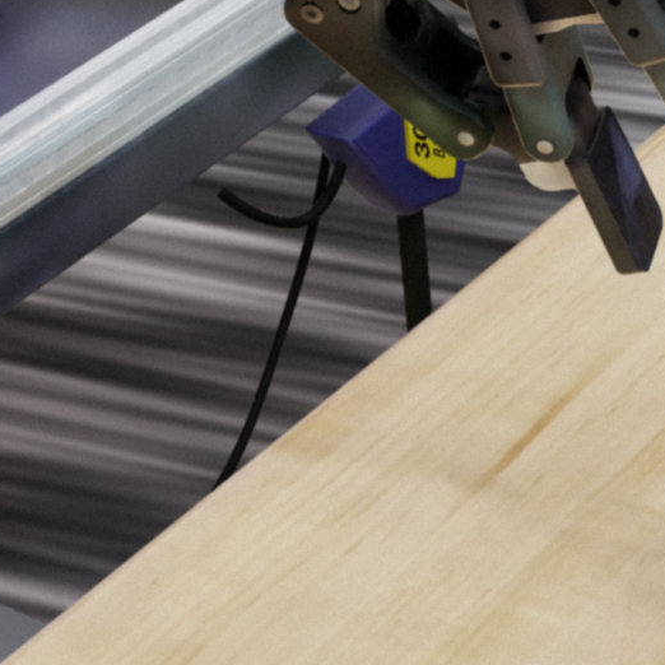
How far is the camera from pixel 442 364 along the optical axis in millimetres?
942

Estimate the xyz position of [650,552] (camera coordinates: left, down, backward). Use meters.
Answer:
(-0.088, 0.061, -0.852)

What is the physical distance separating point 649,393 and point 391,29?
0.223 metres

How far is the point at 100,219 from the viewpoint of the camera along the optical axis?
1.163m

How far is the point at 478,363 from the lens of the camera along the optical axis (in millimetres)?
941

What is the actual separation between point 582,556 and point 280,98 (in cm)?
42.6

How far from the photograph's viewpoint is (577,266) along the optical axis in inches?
38.78

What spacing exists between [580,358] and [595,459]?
5.5cm

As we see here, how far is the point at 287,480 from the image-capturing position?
89.7 cm

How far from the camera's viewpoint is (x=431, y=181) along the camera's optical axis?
135.0cm

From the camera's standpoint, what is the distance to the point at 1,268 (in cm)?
112.3

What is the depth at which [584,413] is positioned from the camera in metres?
0.913

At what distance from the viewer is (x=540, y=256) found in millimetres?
992

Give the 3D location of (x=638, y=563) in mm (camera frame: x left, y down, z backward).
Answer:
(-84, 64, -848)

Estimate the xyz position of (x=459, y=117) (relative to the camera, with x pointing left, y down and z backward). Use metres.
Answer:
(-0.030, -0.050, -0.718)
